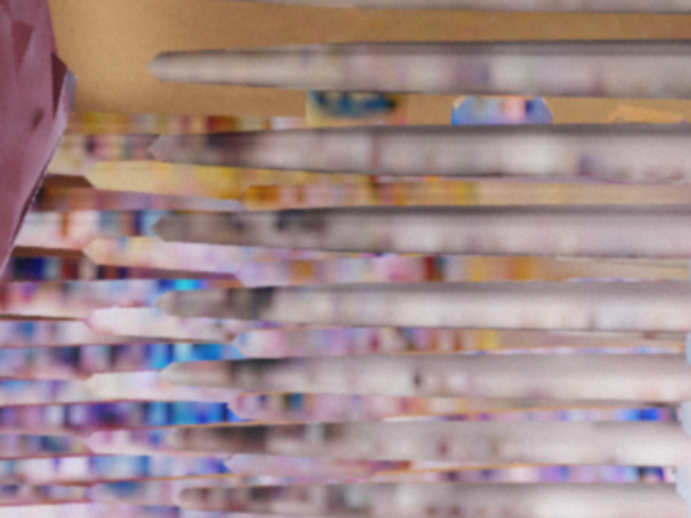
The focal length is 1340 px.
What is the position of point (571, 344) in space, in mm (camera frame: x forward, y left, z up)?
(97, -16, -6)

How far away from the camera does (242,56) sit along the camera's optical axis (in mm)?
86

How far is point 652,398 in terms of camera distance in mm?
90

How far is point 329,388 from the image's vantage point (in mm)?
91

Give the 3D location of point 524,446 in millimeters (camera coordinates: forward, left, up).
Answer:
(92, -12, -13)

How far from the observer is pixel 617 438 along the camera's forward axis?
0.299 ft

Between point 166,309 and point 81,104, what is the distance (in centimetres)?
2.0

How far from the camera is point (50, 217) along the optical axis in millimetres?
94

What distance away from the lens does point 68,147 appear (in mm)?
92

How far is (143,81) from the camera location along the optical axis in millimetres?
99

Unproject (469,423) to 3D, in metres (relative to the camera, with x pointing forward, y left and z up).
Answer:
(0.093, -0.009, -0.011)

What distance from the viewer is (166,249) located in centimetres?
9.3

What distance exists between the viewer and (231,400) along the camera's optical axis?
0.325 ft
